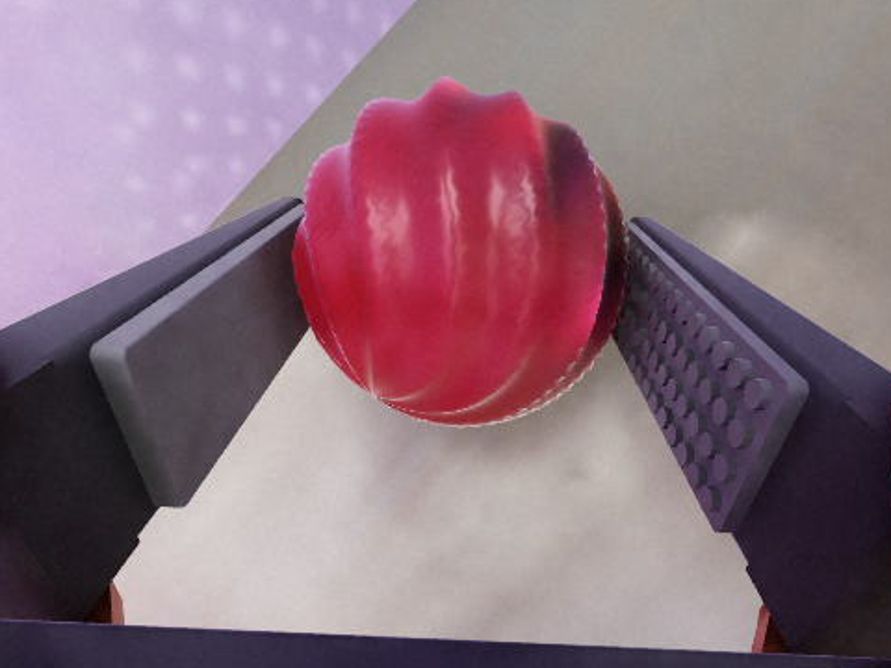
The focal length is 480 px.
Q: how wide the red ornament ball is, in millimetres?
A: I'd estimate 52 millimeters.
